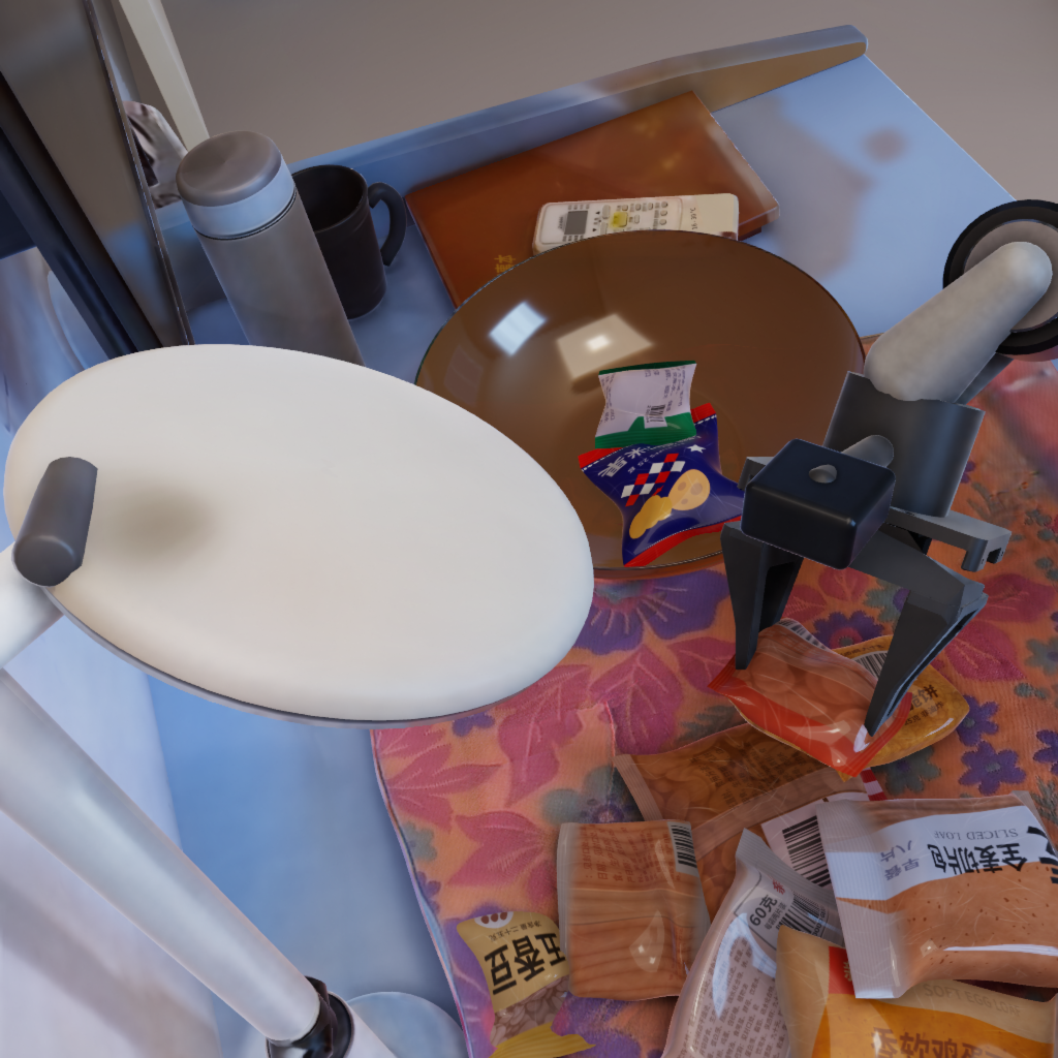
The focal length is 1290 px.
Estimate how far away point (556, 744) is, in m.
0.739
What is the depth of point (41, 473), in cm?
32.6
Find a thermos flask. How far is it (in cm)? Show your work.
Location: (266, 279)
Endpoints: (235, 314), (330, 276)
Size in the image = √((330 − 235)² + (314 − 276)²) = 102 px
Actual size ≈ 6.9 cm
Distance = focal length × actual size ÷ size in the image = 1290 × 6.9 ÷ 102 = 87.3 cm
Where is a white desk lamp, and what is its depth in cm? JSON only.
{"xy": [464, 597], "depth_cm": 33.5}
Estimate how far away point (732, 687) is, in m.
0.551
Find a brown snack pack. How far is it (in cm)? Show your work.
Location: (627, 890)
Endpoints: (631, 822), (636, 1000)
Size in the image = √((636 − 631)² + (1000 − 822)²) = 178 px
Actual size ≈ 8.6 cm
Distance = focal length × actual size ÷ size in the image = 1290 × 8.6 ÷ 178 = 62.3 cm
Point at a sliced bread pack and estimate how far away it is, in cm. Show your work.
Location: (951, 863)
Endpoints: (934, 798), (946, 979)
Size in the image = √((946 − 934)² + (979 − 798)²) = 181 px
Actual size ≈ 8.6 cm
Distance = focal length × actual size ÷ size in the image = 1290 × 8.6 ÷ 181 = 61.3 cm
